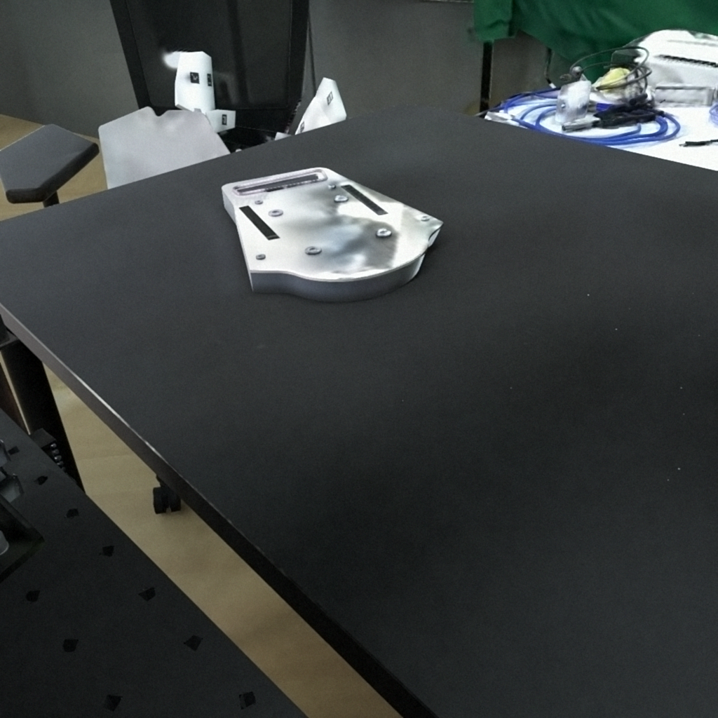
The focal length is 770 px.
### How much farther into the scene does the point at (242,618) lie than the point at (63,512) (centimeters)? Round it.
96 cm

### Tell which is farther away: the silver plate at pixel (332,260) or the point at (46,685).
The silver plate at pixel (332,260)

### Estimate how far from the lens the point at (488,679) is. Use centimeters. Round it.
34 cm

### Which of the point at (387,193) and the point at (678,297) is at the front, depth-wise?
The point at (678,297)

